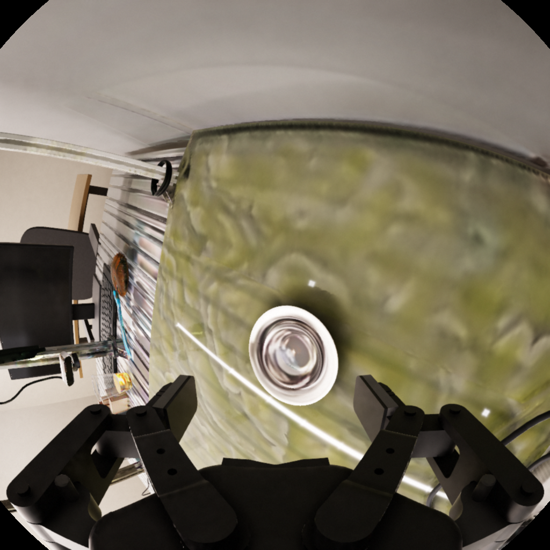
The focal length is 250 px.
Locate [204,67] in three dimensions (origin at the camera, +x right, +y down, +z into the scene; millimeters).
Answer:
(-65, -193, 165)

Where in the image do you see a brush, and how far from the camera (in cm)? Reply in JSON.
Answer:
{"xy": [123, 271], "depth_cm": 46.8}

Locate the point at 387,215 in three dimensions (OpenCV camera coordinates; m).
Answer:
(0.097, -0.051, 0.192)

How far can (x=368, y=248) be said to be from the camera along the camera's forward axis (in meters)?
0.204

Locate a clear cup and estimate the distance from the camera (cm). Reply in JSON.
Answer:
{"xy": [116, 383], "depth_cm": 49.0}

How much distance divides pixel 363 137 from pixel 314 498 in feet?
0.841

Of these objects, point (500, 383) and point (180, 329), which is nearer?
point (500, 383)

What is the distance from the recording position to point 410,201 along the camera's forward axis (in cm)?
18.0

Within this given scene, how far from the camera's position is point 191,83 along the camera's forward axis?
0.198 meters

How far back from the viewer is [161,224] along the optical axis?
1.343 feet

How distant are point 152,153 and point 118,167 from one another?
0.211m

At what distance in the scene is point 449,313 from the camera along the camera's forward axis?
16.1 centimetres

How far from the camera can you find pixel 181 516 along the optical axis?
0.090ft

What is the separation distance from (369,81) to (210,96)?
0.604ft

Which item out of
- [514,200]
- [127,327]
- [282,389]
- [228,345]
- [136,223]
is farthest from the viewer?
[127,327]

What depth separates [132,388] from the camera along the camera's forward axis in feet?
1.778

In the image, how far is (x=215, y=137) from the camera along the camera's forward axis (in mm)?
326

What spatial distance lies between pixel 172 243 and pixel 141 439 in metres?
0.372

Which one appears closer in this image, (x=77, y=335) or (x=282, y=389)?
(x=282, y=389)
